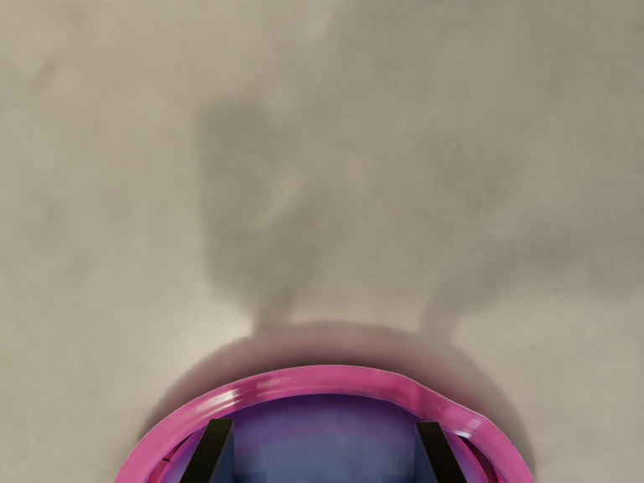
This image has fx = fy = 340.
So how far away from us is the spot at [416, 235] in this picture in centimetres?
roughly 12.2 centimetres
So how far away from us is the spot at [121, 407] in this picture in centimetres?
roughly 13.5 centimetres
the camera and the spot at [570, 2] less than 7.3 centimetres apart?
no
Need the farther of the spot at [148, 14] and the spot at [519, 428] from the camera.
the spot at [519, 428]
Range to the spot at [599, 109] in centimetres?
roughly 11.3 centimetres
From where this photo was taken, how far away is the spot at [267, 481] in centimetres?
roughly 10.0 centimetres
